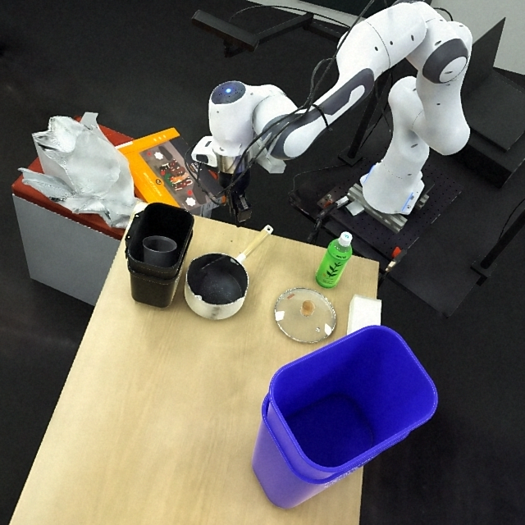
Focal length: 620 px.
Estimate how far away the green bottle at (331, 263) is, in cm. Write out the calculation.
Physical size: about 6.3 cm
Opposite edges: (322, 258), (343, 269)
Apparent size = sqrt((343 - 322)^2 + (269 - 258)^2) = 24 px
Depth = focal length * physical size / apparent size = 620 * 6.3 / 24 = 162.8 cm
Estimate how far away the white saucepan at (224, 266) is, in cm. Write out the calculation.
Physical size: about 14.0 cm
Opposite edges: (199, 256), (248, 276)
Apparent size = sqrt((248 - 199)^2 + (276 - 256)^2) = 53 px
Depth = focal length * physical size / apparent size = 620 * 14.0 / 53 = 163.8 cm
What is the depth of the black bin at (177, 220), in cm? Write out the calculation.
Physical size: about 14.5 cm
Opposite edges: (128, 229), (185, 249)
Apparent size = sqrt((185 - 128)^2 + (249 - 229)^2) = 60 px
Depth = focal length * physical size / apparent size = 620 * 14.5 / 60 = 149.8 cm
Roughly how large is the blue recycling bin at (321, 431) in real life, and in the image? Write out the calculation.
Physical size: about 29.8 cm
Opposite edges: (277, 438), (417, 358)
Apparent size = sqrt((417 - 277)^2 + (438 - 358)^2) = 161 px
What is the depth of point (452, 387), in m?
2.512
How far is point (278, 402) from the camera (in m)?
1.253
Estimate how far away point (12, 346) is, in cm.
227.8
